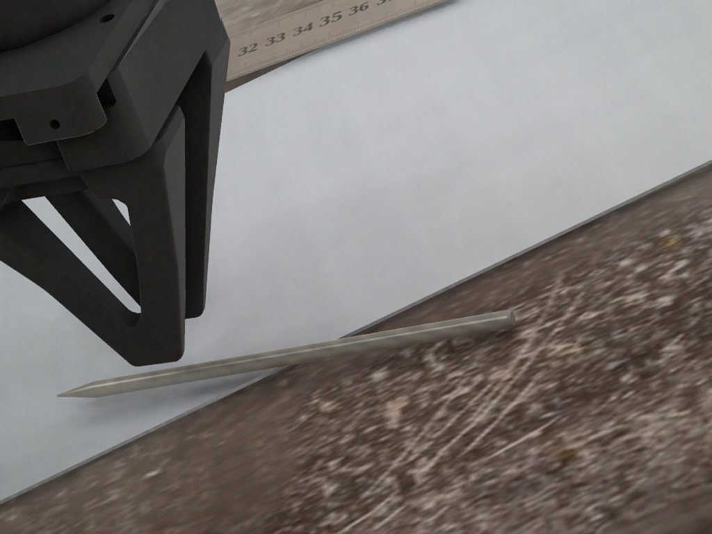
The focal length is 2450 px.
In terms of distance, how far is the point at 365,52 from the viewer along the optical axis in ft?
2.57

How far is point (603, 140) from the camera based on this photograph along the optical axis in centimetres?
66.7

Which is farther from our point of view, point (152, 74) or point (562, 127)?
point (562, 127)

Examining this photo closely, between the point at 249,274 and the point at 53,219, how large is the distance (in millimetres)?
109

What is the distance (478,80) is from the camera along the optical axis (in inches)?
28.78

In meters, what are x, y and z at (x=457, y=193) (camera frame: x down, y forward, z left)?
(-0.020, 0.676, -0.028)

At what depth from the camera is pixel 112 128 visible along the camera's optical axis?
0.56m

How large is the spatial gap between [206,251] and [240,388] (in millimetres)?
37

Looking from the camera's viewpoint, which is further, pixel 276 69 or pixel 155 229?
pixel 276 69

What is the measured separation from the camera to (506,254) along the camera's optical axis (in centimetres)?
63.6

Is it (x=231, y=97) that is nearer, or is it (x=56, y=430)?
(x=56, y=430)

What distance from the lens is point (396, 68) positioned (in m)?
0.76

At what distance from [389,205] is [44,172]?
0.14m

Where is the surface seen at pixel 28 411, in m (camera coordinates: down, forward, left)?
(0.040, 0.670, 0.090)

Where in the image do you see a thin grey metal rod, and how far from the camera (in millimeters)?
[306, 355], 627 millimeters

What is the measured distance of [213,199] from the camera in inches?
28.97

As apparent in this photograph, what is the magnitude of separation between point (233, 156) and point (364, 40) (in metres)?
0.07

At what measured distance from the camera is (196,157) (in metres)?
0.62
